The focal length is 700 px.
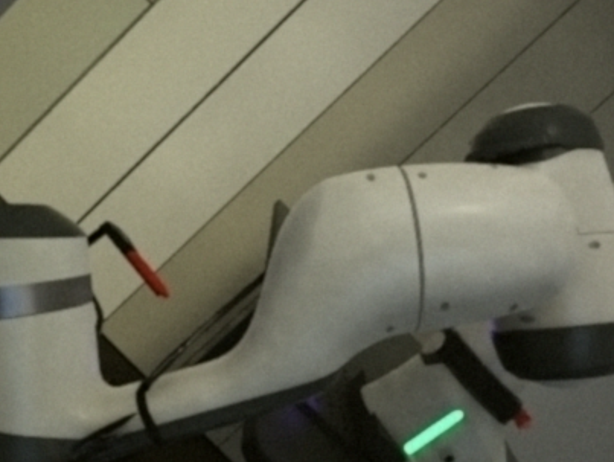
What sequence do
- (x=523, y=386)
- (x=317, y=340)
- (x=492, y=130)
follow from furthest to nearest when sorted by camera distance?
(x=523, y=386) → (x=492, y=130) → (x=317, y=340)

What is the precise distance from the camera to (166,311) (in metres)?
2.224

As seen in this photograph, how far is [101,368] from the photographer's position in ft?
6.937

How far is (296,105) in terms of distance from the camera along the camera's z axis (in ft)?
6.901

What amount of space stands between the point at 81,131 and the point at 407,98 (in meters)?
1.000

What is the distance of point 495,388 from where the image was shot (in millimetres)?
803

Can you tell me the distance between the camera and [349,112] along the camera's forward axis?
6.902 feet

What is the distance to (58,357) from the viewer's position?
1.415 feet

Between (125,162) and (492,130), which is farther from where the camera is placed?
(125,162)

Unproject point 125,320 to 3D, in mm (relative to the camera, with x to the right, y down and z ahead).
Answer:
(-579, 287, 2232)

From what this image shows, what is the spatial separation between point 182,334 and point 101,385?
1.805 meters

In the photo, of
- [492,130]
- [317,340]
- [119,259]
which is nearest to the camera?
[317,340]

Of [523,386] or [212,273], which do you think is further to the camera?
[212,273]

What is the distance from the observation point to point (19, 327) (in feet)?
1.372

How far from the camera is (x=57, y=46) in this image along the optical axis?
2.084 m

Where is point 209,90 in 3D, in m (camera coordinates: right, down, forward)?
(-0.296, -0.425, 2.102)

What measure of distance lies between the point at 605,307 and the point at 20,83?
78.92 inches

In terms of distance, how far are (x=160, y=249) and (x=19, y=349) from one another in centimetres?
179.4

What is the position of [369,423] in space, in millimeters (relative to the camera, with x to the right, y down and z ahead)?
(73, 223, 819)

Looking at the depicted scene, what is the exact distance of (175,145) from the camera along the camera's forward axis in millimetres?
2131

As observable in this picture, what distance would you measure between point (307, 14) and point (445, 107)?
499 millimetres

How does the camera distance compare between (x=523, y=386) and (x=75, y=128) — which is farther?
(x=75, y=128)

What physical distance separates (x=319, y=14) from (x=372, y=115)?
33.7 centimetres
